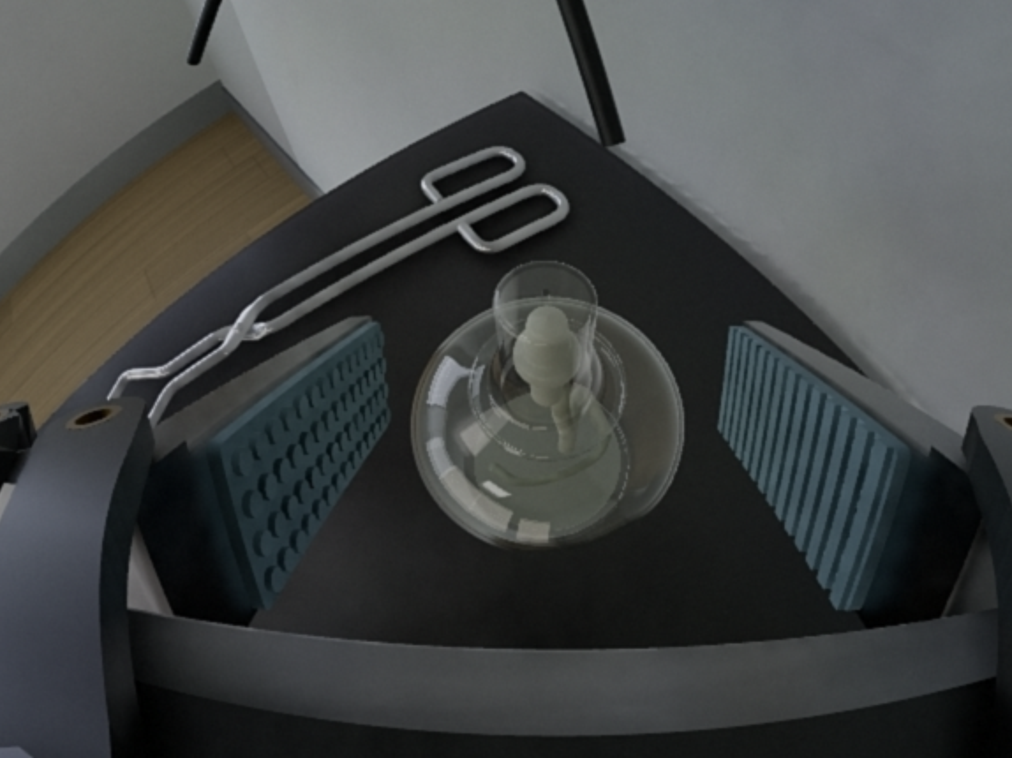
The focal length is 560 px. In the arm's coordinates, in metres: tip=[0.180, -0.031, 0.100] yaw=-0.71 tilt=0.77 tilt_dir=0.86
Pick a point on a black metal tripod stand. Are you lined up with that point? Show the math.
Black metal tripod stand: at (609, 131)
Where the gripper would land, going straight down: (553, 440)
Gap right in the image: about 0.011 m
Gap up in the image: about 0.048 m
Image right, in the arm's axes = (cos(yaw), sin(yaw)) = (cos(-0.71), sin(-0.71)) = (0.758, -0.652)
Image up, in the arm's axes = (-sin(yaw), cos(yaw)) = (0.652, 0.758)
Move = gap right * image right + gap up * image up = 0.011 * (0.758, -0.652) + 0.048 * (0.652, 0.758) = (0.040, 0.029) m
Target = tip + move = (0.180, -0.031) + (0.040, 0.029) = (0.220, -0.002) m
Distance to move = sqrt(0.040^2 + 0.029^2) = 0.049 m
Lined up (within 0.02 m)? 0.049 >= 0.02, so no
